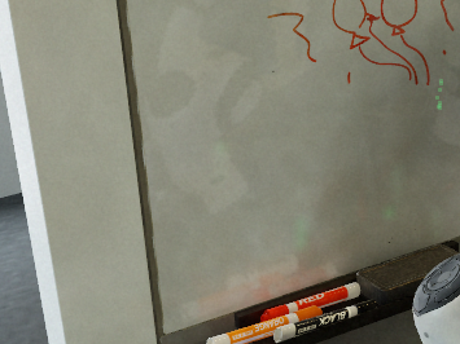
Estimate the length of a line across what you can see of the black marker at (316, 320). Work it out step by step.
True size ≈ 9.7 cm
Edge pixels: (273, 336), (356, 307)
Size in pixels = √((356 - 273)² + (336 - 307)²) = 88 px
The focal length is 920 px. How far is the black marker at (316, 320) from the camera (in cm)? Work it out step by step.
Distance = focal length × true size / size in pixels = 920 × 9.7 / 88 = 101.4 cm
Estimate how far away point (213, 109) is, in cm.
93.1
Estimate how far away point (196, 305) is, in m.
1.008
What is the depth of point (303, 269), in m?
1.054
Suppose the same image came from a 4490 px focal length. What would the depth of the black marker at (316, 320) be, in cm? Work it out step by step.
Distance = focal length × true size / size in pixels = 4490 × 9.7 / 88 = 494.9 cm
